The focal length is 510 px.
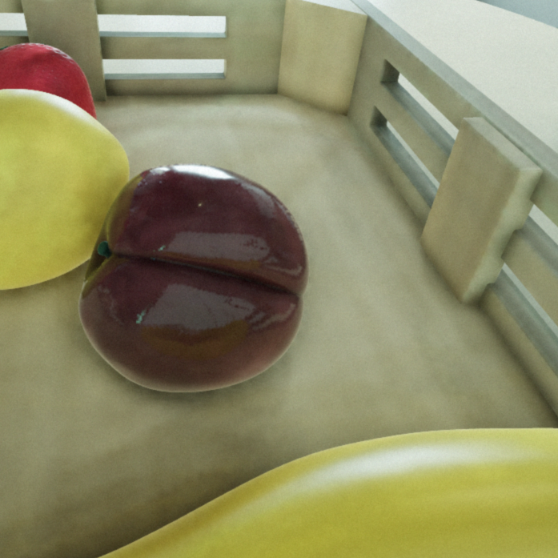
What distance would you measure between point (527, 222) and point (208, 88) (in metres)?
0.17

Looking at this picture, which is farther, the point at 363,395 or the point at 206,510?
the point at 363,395

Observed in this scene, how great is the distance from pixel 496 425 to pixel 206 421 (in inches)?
2.78

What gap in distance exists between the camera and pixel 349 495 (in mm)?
76

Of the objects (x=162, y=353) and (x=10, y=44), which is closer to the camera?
(x=162, y=353)

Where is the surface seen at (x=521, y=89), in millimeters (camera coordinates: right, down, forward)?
(148, -116, 314)

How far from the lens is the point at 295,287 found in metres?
0.12

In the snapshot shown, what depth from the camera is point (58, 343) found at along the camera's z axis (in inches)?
5.32

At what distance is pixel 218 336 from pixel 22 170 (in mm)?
61

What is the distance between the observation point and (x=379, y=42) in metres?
0.21

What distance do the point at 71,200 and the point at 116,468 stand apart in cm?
6.2

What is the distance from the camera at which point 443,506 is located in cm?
7.3

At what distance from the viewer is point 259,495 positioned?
0.08m

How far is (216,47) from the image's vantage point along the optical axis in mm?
240

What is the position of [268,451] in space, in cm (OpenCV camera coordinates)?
(-0.3, 3.9, 12.1)

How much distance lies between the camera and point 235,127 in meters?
0.23

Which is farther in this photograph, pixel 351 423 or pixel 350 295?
pixel 350 295

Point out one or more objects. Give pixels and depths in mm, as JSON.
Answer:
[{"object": "dark purple plum toy", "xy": [222, 241], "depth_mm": 104}, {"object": "toy lemon", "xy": [29, 189], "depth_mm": 115}]
